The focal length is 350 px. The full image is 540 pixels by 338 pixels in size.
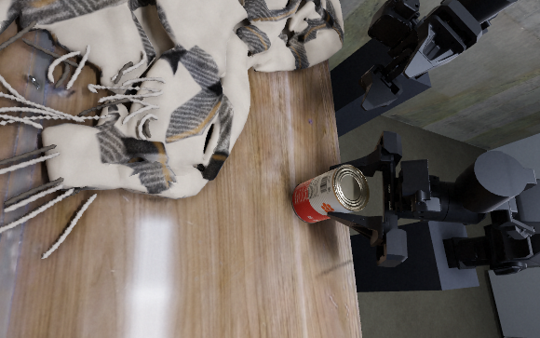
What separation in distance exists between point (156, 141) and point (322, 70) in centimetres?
39.3

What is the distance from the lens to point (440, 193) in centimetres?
45.8

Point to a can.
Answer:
(330, 196)

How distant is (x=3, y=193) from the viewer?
355mm

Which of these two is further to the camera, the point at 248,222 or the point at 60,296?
the point at 248,222

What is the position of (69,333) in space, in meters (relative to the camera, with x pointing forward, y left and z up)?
(0.349, 0.200, -0.165)

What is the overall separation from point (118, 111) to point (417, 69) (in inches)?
14.31

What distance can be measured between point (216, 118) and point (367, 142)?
1.738 m

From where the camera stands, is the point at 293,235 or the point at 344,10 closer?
the point at 293,235

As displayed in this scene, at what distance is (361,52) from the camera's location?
0.951 meters

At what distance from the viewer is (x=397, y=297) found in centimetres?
183.0

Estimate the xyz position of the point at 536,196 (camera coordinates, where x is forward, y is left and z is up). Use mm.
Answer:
(445, -346, -35)

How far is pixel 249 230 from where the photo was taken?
0.491 meters

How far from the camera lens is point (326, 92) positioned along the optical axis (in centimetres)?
67.2

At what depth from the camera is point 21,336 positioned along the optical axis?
1.081 ft

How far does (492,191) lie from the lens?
0.379 meters

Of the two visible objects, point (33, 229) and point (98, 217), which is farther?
point (98, 217)

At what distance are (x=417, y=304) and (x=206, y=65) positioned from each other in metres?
1.898
